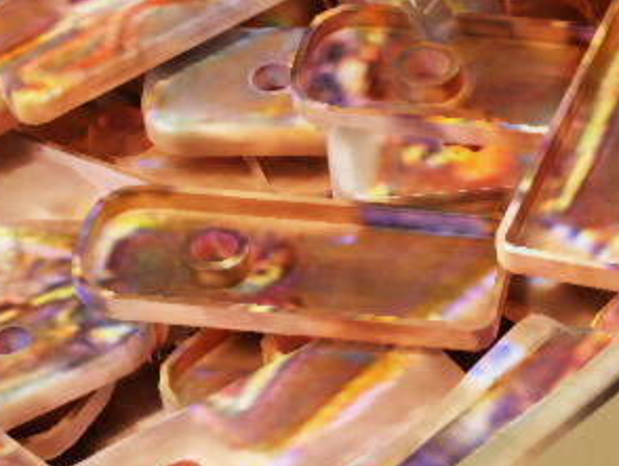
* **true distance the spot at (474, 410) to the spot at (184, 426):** 5 centimetres
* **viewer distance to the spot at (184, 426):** 50 centimetres
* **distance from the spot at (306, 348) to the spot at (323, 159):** 5 centimetres
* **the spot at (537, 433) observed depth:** 43 centimetres
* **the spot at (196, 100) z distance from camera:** 55 centimetres
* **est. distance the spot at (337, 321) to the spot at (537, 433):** 7 centimetres
